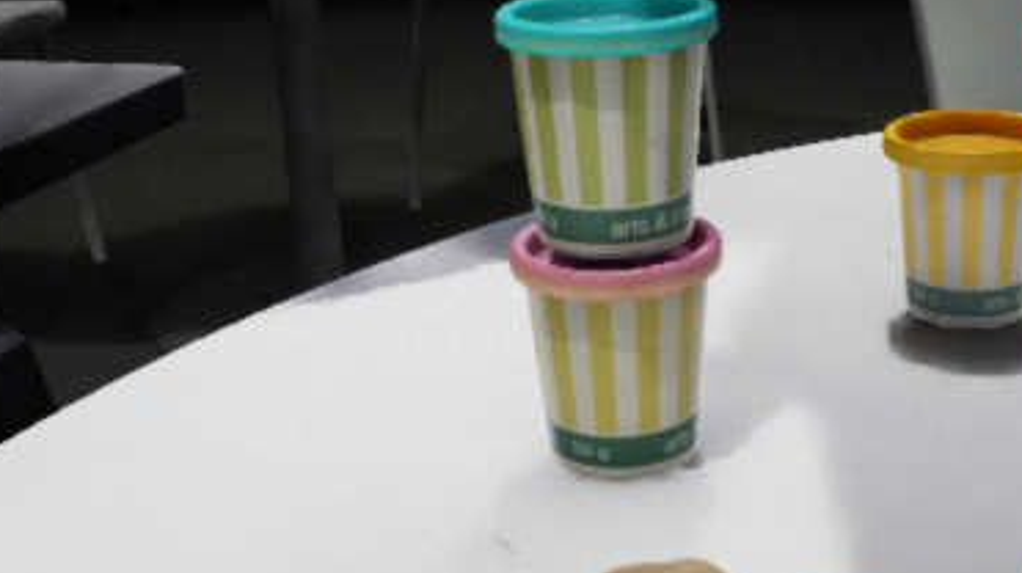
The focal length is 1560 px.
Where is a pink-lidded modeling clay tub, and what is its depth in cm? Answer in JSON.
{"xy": [585, 356], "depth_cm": 36.3}
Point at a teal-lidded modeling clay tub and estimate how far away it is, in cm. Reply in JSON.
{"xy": [640, 169], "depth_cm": 35.2}
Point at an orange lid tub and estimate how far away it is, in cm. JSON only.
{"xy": [957, 254], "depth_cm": 45.1}
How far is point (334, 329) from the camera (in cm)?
47.4
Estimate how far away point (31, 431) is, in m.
0.412
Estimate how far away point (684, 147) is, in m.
0.359
